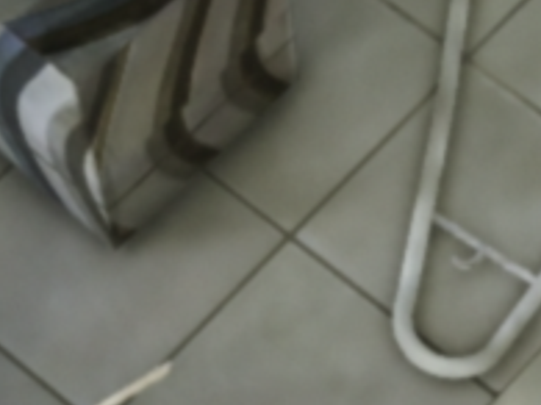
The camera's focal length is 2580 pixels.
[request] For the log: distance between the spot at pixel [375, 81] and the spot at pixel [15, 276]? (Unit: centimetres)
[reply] 17.1
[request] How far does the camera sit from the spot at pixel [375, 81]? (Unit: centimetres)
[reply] 108.8
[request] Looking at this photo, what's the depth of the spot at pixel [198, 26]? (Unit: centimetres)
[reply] 98.8
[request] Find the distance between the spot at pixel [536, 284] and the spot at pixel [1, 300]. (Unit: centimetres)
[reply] 21.6
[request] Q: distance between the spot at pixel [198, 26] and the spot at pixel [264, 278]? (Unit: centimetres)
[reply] 11.8
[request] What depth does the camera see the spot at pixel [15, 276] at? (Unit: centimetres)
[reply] 105.6
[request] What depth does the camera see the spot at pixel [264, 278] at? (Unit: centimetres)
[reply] 104.7
